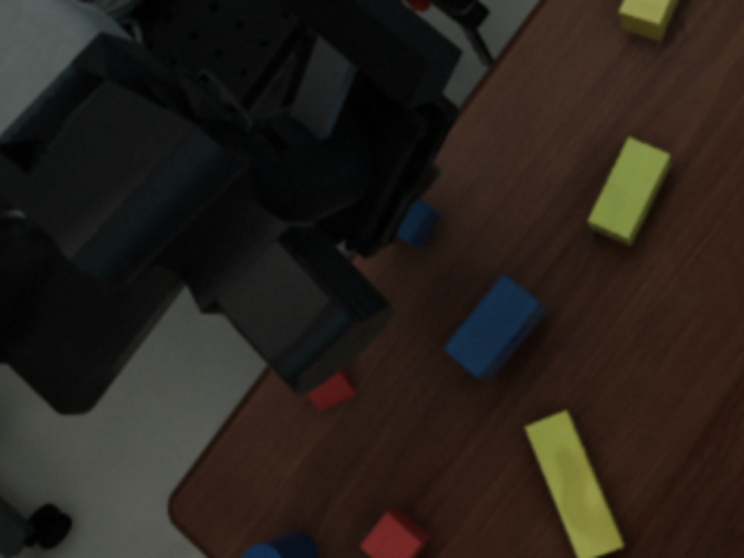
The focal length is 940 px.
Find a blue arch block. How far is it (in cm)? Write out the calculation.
Pixel: (469, 350)
Endpoints: (463, 365), (524, 290)
Size in the image = √((524 − 463)² + (365 − 290)²) = 97 px
True size ≈ 5.9 cm
Depth = focal length × true size ÷ size in the image = 940 × 5.9 ÷ 97 = 57.2 cm
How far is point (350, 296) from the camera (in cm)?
38.9
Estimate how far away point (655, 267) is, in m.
0.615
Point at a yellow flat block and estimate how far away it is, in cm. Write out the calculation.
Pixel: (561, 442)
Endpoints: (546, 419), (602, 555)
Size in the image = √((602 − 546)² + (555 − 419)²) = 147 px
True size ≈ 8.9 cm
Depth = focal length × true size ÷ size in the image = 940 × 8.9 ÷ 147 = 56.9 cm
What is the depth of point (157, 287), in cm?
68.2
